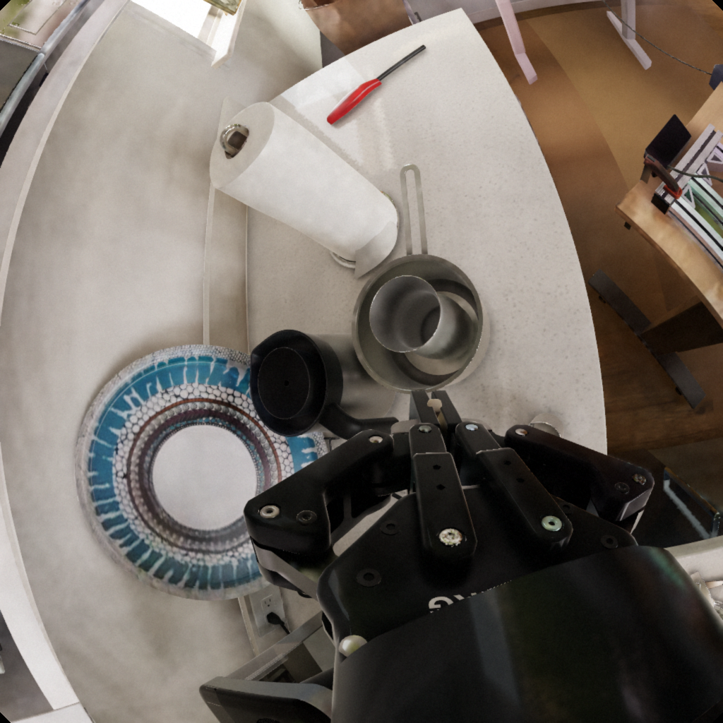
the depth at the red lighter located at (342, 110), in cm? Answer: Around 59.5cm.
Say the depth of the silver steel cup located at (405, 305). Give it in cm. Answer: Around 43.7cm.
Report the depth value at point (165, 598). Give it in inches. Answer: Around 17.4in.
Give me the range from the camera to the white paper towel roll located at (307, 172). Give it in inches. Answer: Around 14.1in.
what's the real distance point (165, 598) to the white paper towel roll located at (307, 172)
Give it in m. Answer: Around 0.700m.
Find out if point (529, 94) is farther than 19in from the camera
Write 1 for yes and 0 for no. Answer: 1
